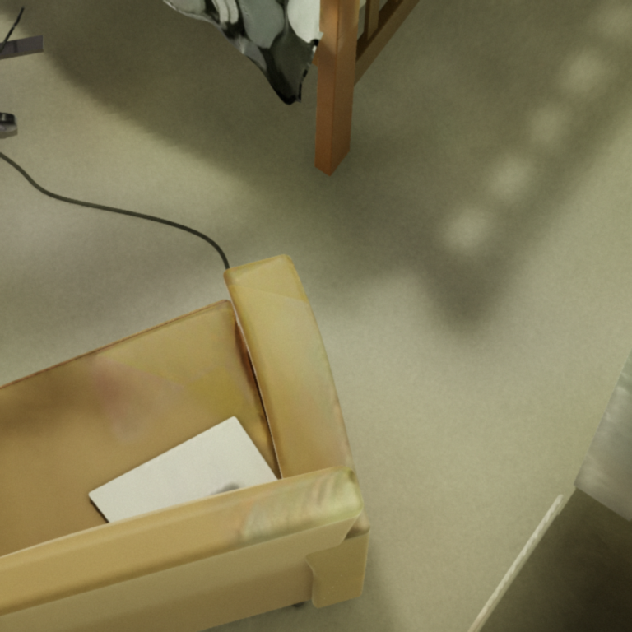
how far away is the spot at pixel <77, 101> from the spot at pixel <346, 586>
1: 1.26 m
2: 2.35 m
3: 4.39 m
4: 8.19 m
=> 1
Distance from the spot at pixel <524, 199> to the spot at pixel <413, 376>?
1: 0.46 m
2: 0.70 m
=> 1
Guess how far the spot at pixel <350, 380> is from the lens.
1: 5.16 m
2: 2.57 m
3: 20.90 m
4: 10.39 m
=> 1
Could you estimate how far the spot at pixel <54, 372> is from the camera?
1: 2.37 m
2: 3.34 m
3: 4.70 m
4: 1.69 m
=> 3
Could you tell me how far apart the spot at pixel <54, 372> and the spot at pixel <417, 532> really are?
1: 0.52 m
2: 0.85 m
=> 2
